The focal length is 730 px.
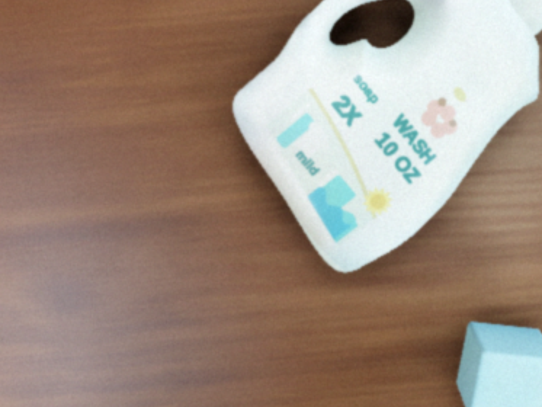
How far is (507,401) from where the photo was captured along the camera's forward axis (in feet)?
0.700

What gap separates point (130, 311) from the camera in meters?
0.238

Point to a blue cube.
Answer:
(502,365)

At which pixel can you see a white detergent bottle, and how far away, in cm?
(388, 119), 18.6 cm

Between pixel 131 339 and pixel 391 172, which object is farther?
pixel 131 339

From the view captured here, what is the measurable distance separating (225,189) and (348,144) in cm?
5.1

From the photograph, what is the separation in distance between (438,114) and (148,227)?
9.7cm

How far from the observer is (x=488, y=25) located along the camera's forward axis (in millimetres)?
181

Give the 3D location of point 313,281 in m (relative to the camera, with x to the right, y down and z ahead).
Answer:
(0.014, 0.025, 0.232)

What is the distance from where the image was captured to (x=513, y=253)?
0.739ft

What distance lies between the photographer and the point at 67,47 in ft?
0.715

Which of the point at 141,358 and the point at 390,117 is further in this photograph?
the point at 141,358

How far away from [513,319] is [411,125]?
0.084 m

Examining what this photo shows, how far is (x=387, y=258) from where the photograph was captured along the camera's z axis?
228 mm

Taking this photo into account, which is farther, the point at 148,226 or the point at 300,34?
the point at 148,226

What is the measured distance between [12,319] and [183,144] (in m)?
0.081

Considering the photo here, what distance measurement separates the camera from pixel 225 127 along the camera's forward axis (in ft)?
0.724

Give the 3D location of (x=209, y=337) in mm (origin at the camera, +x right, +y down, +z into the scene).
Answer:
(-20, 44, 239)

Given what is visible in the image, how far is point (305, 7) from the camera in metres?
0.211
